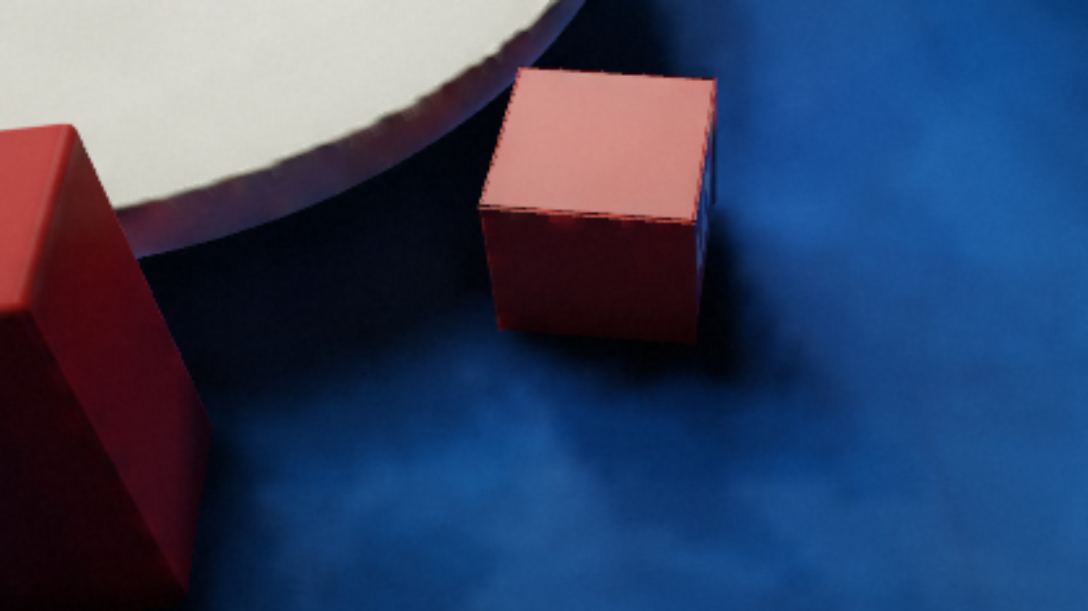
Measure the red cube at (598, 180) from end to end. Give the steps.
Actual span ≈ 4.0 cm
Endpoints: (587, 336), (606, 72)
Span in pixels = √((606 - 587)² + (336 - 72)²) = 265 px
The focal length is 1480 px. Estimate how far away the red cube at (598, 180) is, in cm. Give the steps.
Distance from the camera = focal length · actual span / span in pixels = 1480 · 4.0 / 265 = 22.3 cm
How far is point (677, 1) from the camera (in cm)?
28.1
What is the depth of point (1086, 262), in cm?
23.2
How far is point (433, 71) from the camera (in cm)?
26.2
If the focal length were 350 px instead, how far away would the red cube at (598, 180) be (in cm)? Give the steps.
Distance from the camera = focal length · actual span / span in pixels = 350 · 4.0 / 265 = 5.3 cm
